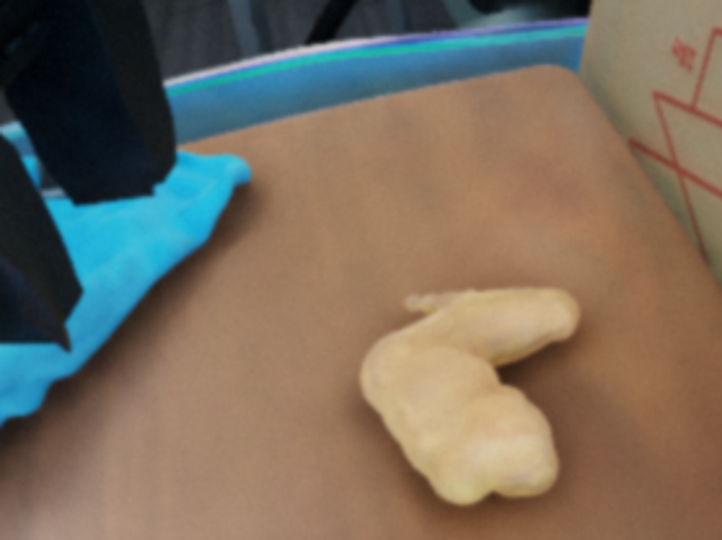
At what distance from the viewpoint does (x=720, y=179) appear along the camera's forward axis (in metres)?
0.20

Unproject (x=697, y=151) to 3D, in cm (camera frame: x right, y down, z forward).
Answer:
(9.0, -3.4, 21.2)

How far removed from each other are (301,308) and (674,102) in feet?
0.39

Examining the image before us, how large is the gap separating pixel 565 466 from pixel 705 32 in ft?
0.39

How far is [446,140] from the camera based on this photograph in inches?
10.58

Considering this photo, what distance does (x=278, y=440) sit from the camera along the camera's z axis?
0.633 feet

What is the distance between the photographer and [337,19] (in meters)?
0.69

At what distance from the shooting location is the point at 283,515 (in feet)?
0.58

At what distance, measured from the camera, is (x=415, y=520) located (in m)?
0.17

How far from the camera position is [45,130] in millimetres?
152

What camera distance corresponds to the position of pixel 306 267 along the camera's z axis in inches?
9.27

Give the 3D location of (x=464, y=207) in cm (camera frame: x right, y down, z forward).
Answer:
(3.0, -1.8, 24.2)

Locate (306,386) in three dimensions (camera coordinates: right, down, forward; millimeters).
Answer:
(-14, 28, 203)

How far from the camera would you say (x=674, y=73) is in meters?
0.22
